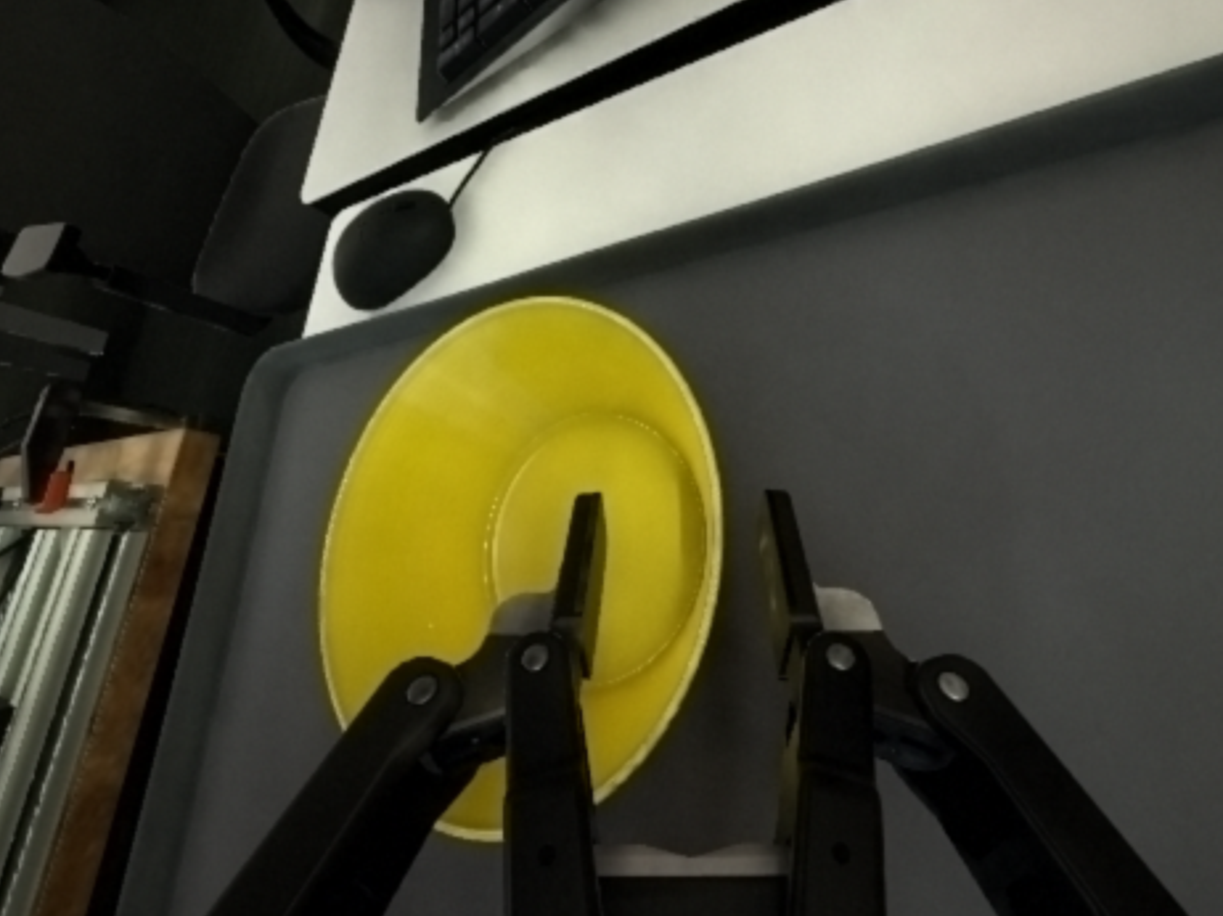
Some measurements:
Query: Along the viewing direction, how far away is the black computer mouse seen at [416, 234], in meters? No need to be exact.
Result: about 0.34 m
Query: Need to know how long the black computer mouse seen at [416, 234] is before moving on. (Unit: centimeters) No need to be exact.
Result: about 9 cm
